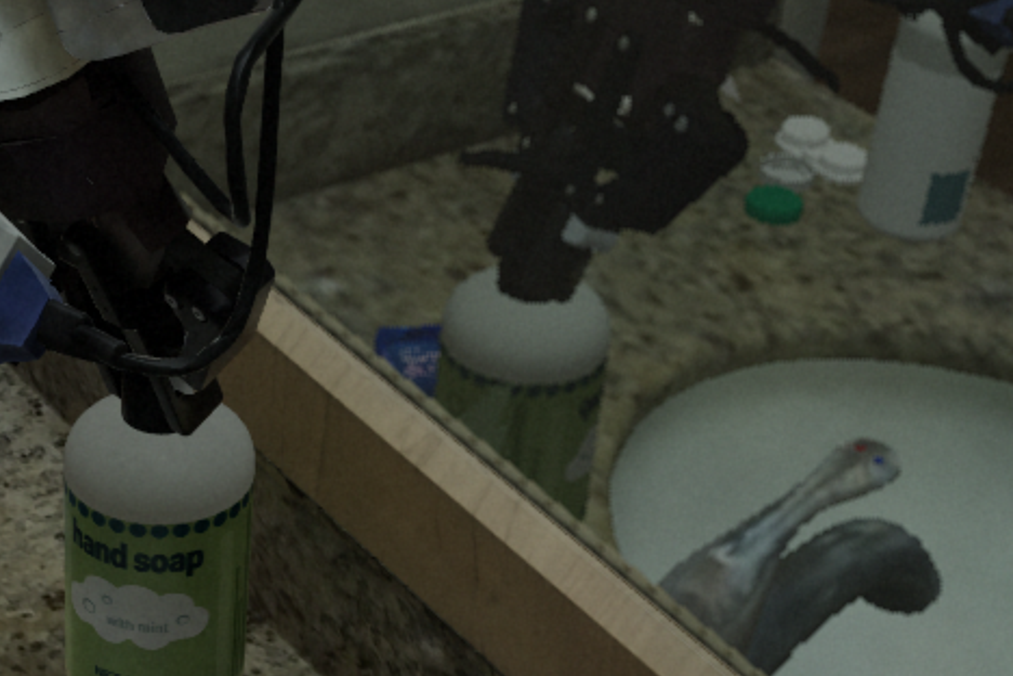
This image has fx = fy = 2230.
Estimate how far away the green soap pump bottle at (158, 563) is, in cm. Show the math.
Physical size: about 6.6 cm
Opposite edges: (65, 563), (248, 563)
Size in the image = 248 - 65 = 183 px
Distance = focal length * physical size / size in the image = 2230 * 6.6 / 183 = 80.4 cm
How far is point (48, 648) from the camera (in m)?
0.899
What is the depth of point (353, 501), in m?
0.833
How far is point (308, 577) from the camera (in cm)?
88.3
